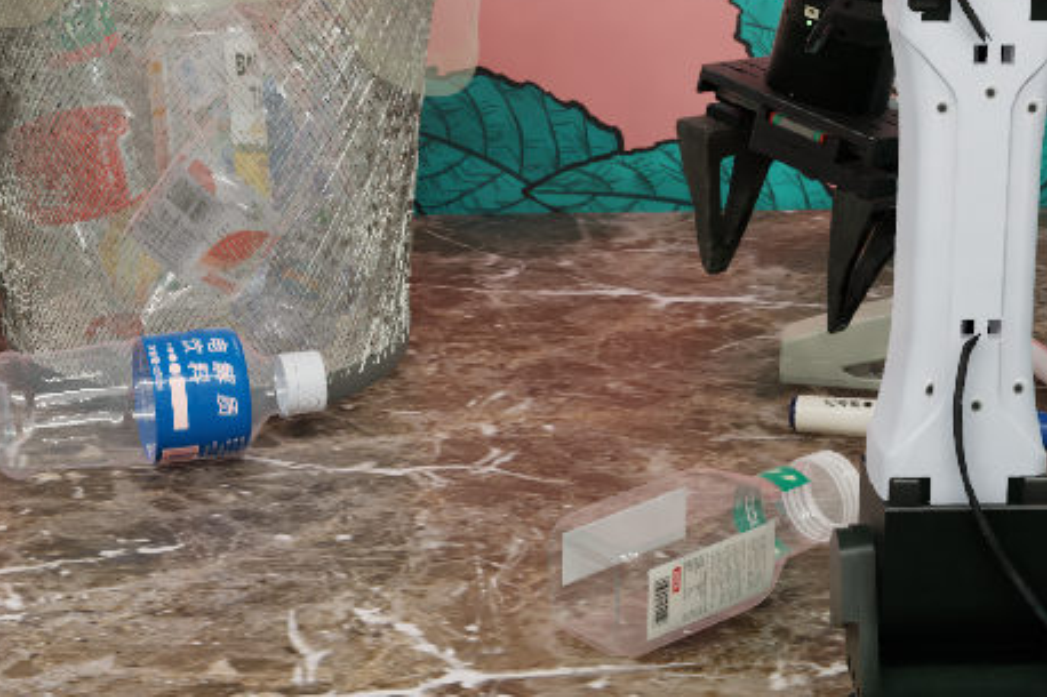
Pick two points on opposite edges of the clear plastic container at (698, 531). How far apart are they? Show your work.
Physical size ≈ 7.1 cm
Opposite edges: (665, 475), (722, 619)
Size in the image = √((722 − 665)² + (619 − 475)²) = 155 px
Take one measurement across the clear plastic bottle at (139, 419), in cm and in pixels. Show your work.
Physical size ≈ 6.2 cm
Opposite edges: (130, 338), (144, 463)
Size in the image = √((144 − 130)² + (463 − 338)²) = 126 px
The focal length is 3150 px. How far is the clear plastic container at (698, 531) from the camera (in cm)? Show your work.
Distance from the camera = focal length × physical size ÷ size in the image = 3150 × 7.1 ÷ 155 = 144.3 cm
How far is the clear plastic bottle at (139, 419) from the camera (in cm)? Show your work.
Distance from the camera = focal length × physical size ÷ size in the image = 3150 × 6.2 ÷ 126 = 155.0 cm
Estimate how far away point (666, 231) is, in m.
1.89
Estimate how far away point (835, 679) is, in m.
1.36
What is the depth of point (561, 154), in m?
1.95
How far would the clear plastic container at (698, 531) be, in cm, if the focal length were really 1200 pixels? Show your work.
Distance from the camera = focal length × physical size ÷ size in the image = 1200 × 7.1 ÷ 155 = 55.0 cm
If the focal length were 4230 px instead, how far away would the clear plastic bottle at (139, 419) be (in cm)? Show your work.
Distance from the camera = focal length × physical size ÷ size in the image = 4230 × 6.2 ÷ 126 = 208.1 cm
